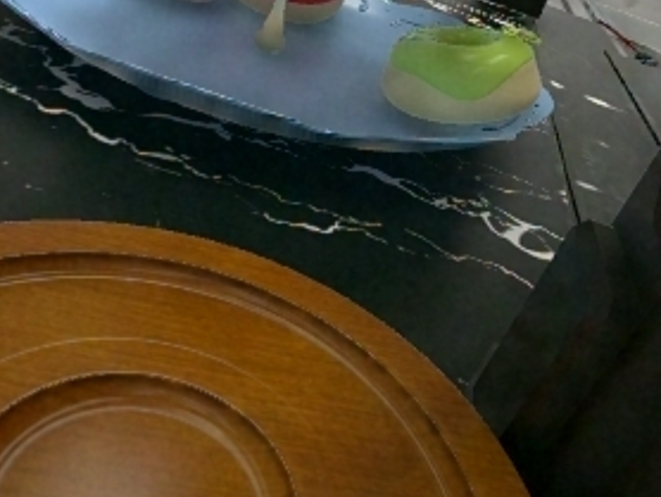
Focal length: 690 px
When you look at this picture and think about how far things are from the camera, which would you say is nearer, the green donut at (436, 63) or the surface at (20, 388)?
=> Looking at the green donut at (436, 63) and the surface at (20, 388), what sits nearer the lens is the surface at (20, 388).
When you look at this picture and think about how far things are from the camera, which would you say is nearer, the surface at (153, 479) or the surface at (593, 117)?
=> Looking at the surface at (153, 479) and the surface at (593, 117), what sits nearer the lens is the surface at (153, 479).
When you look at this picture and think about how far things are from the camera, which would you say is nearer, the surface at (227, 391) or the surface at (150, 115)?
=> Looking at the surface at (227, 391) and the surface at (150, 115), what sits nearer the lens is the surface at (227, 391).
Please report the distance between the lens and the surface at (317, 91).
=> The depth of the surface at (317, 91) is 0.310 metres.
I want to know how far the surface at (429, 51) is from the camera.
=> Measured from the camera, the surface at (429, 51) is 0.297 metres away.
Please determine how far apart the green donut at (436, 63) and the surface at (227, 391) are.
=> A straight line from the green donut at (436, 63) to the surface at (227, 391) would be 0.224 metres long.
